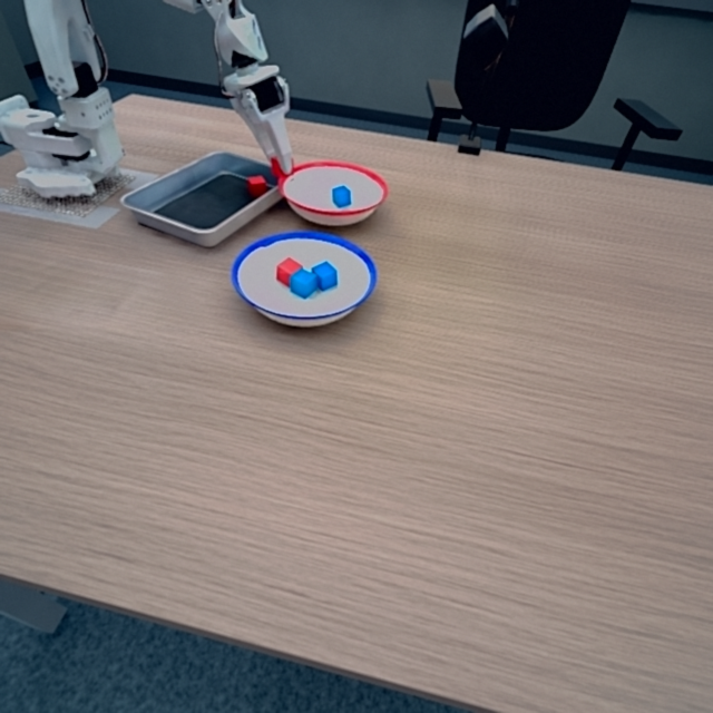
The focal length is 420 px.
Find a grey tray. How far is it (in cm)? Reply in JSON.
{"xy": [173, 203], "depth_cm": 54.1}
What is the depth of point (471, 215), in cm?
58.8
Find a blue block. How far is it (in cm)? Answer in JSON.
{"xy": [302, 286], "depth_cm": 41.4}
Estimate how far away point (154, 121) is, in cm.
73.6
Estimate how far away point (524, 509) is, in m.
0.295
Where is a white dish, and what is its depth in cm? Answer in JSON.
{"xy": [265, 254], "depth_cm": 44.2}
